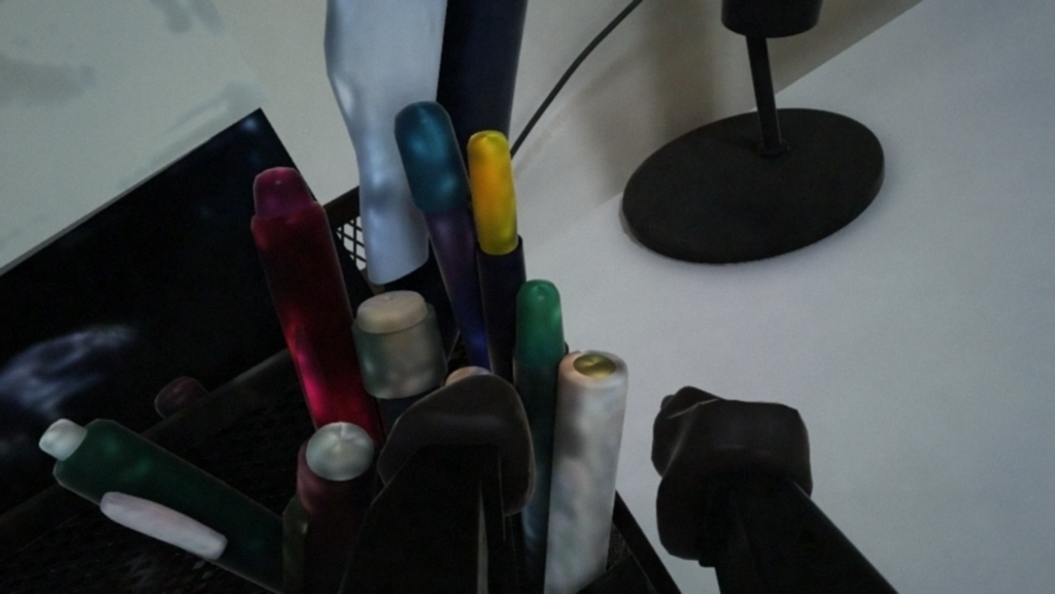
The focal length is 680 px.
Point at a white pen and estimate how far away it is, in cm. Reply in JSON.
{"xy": [588, 464], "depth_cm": 8.5}
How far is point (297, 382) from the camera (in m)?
0.118
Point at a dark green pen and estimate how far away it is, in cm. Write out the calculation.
Location: (142, 486)
Edge pixels: (150, 536), (190, 464)
Size in pixels = sqrt((190 - 150)**2 + (536 - 464)**2) = 82 px
Actual size ~ 1.1 cm
Distance = focal length * actual size / size in pixels = 680 * 1.1 / 82 = 9.1 cm
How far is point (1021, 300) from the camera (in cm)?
22.1
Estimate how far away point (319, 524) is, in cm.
8.3
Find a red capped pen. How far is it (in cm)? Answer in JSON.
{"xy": [305, 251], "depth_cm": 8.8}
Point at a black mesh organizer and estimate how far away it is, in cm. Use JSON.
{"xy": [48, 508], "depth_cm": 10.8}
